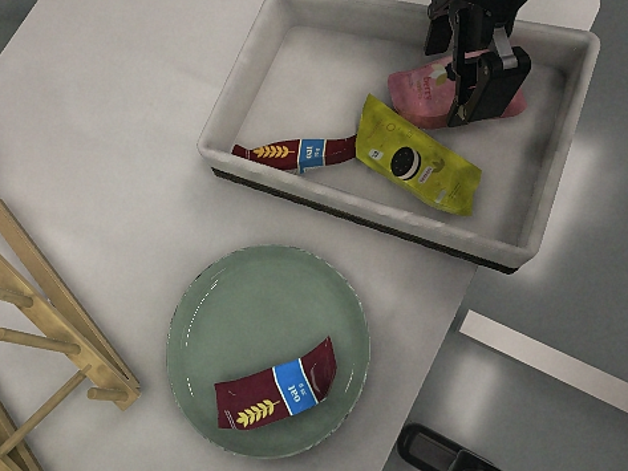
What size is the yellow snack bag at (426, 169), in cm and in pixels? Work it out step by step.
Physical span ≈ 12.4 cm
Edges: (359, 123), (472, 201)
Span in pixels = √((472 - 359)² + (201 - 123)²) = 137 px
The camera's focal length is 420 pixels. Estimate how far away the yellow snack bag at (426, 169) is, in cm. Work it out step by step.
Depth = focal length × physical span / span in pixels = 420 × 12.4 / 137 = 38.0 cm
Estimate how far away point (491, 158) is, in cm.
38.1
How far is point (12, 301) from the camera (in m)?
0.344
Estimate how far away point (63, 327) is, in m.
0.361
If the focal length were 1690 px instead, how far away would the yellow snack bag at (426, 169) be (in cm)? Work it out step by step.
Depth = focal length × physical span / span in pixels = 1690 × 12.4 / 137 = 153.0 cm
